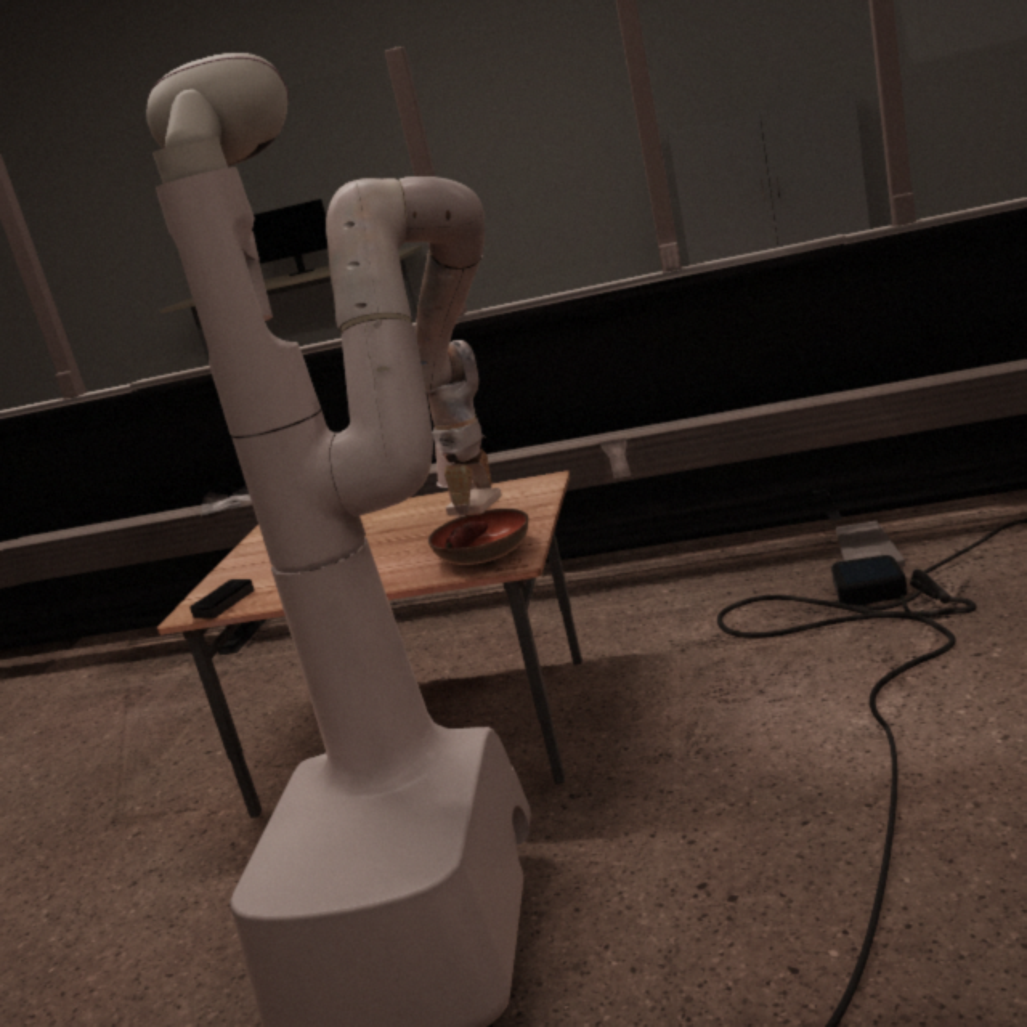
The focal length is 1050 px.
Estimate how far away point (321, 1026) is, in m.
1.471
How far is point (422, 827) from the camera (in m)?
1.554
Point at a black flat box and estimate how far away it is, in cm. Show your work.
Pixel: (219, 599)
Opposite edges: (194, 617), (251, 579)
Apparent span = sqrt((251 - 194)^2 + (617 - 579)^2) = 69 px
Actual span ≈ 14.1 cm
Distance from the camera = focal length * actual span / apparent span = 1050 * 14.1 / 69 = 214.6 cm
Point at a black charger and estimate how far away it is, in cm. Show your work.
Pixel: (870, 578)
Opposite edges: (832, 584), (903, 572)
Apparent span = sqrt((903 - 832)^2 + (584 - 572)^2) = 72 px
Actual span ≈ 16.7 cm
Distance from the camera = focal length * actual span / apparent span = 1050 * 16.7 / 72 = 243.5 cm
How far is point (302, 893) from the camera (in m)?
1.475
